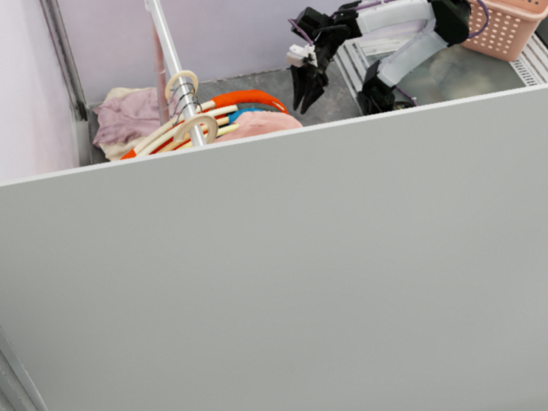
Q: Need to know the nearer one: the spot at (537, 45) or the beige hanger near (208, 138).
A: beige hanger near (208, 138)
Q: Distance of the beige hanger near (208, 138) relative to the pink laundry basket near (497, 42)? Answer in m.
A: 1.19
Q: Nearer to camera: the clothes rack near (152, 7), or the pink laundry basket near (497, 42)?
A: clothes rack
